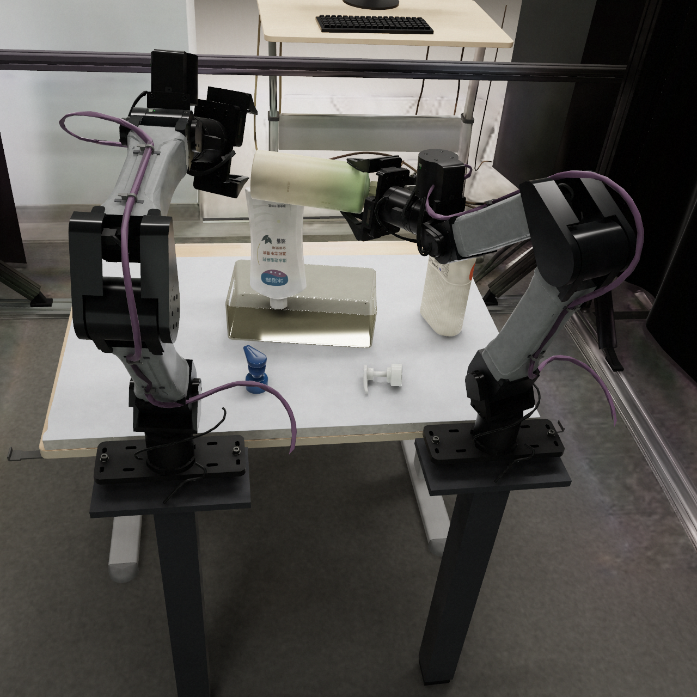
depth reading for the surface at (592,686): 1.50 metres
the green bottle at (310,188) camera range: 1.19 metres
lens-to-surface at (403,381) distance: 1.28 metres
